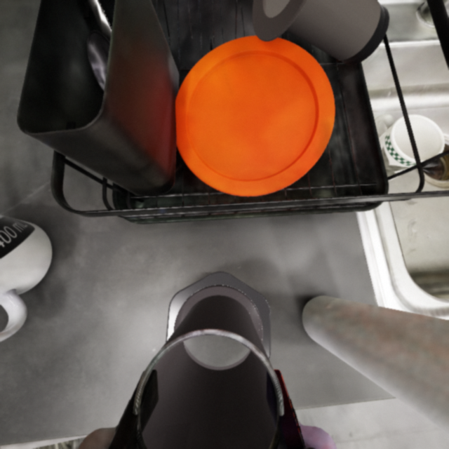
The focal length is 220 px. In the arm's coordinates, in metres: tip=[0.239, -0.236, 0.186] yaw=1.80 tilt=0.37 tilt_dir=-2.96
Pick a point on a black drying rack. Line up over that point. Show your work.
Black drying rack: at (203, 209)
Going straight down, the gripper lands at: (216, 323)
Gap right in the picture ≈ -0.008 m
Gap up in the picture ≈ 0.098 m
Picture right, in the arm's axes = (cos(yaw), sin(yaw)) = (cos(1.80), sin(1.80)) = (-0.227, 0.974)
Picture up, in the arm's axes = (-sin(yaw), cos(yaw)) = (-0.974, -0.227)
Move = gap right × picture right + gap up × picture up = -0.008 × (-0.227, 0.974) + 0.098 × (-0.974, -0.227) = (-0.094, -0.030) m
Goal = tip + move = (0.239, -0.236) + (-0.094, -0.030) = (0.145, -0.266) m
Length of the move = √((-0.094)² + (-0.030)²) = 0.099 m
Already lined up (within 0.02 m)? 0.099 ≥ 0.02, so no
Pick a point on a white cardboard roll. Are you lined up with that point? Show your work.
White cardboard roll: at (382, 345)
Going straight down, the gripper lands at: (216, 323)
Gap right in the picture ≈ 0.098 m
Gap up in the picture ≈ 0.015 m (measured in the arm's xy plane; from this camera angle, the point appears below the landing spot)
Picture right, in the arm's axes = (cos(yaw), sin(yaw)) = (cos(1.80), sin(1.80)) = (-0.227, 0.974)
Picture up, in the arm's axes = (-sin(yaw), cos(yaw)) = (-0.974, -0.227)
Move = gap right × picture right + gap up × picture up = 0.098 × (-0.227, 0.974) + 0.015 × (-0.974, -0.227) = (-0.037, 0.092) m
Goal = tip + move = (0.239, -0.236) + (-0.037, 0.092) = (0.202, -0.144) m
Length of the move = √((-0.037)² + 0.092²) = 0.099 m
Lined up (within 0.02 m)? 0.099 ≥ 0.02, so no
